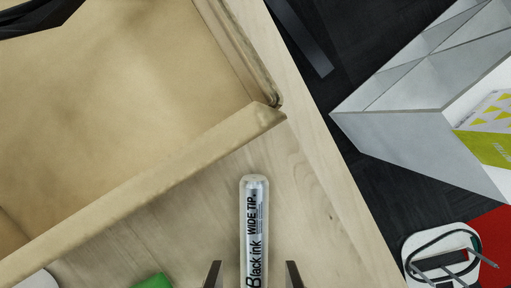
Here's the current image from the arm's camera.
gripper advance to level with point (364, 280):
1.0 in
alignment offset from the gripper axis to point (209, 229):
1.4 in to the left, 1.0 in up
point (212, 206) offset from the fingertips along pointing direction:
0.3 in
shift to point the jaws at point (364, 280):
3.7 in to the right, 0.8 in down
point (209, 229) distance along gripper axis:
0.5 in
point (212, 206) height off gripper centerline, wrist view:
1.8 in up
